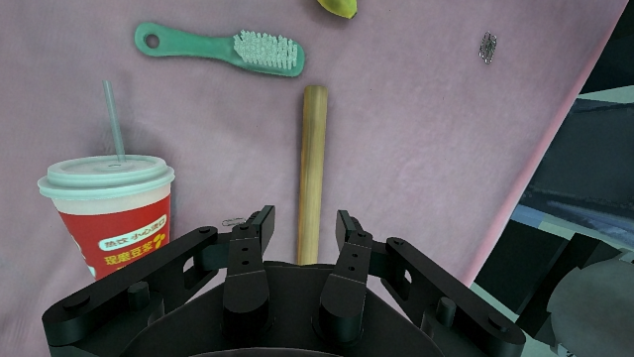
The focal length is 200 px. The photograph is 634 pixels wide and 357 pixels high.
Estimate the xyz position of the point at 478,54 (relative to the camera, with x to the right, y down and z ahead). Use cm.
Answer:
(19.5, -15.0, 24.0)

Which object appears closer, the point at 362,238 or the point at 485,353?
the point at 485,353

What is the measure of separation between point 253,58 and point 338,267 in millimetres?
210

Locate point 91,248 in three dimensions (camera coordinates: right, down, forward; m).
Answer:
(-0.189, 0.058, 0.167)

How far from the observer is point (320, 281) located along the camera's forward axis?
0.074 meters

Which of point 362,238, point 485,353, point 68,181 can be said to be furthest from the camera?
point 68,181

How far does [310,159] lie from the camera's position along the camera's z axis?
0.216 meters

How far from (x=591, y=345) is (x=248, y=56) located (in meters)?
0.546

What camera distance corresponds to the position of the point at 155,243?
0.196 meters

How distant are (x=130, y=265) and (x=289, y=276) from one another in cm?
5.9

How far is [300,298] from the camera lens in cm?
6.5

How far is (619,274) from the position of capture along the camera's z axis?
0.264m

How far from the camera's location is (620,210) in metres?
0.316

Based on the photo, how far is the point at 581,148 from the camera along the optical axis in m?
0.382

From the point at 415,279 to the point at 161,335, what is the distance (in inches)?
3.47

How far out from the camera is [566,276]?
0.287 meters

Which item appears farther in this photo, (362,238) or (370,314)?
(362,238)

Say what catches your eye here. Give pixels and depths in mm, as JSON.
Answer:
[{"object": "wooden rod", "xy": [306, 198], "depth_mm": 224}, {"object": "green brush", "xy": [191, 45], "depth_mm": 205}]
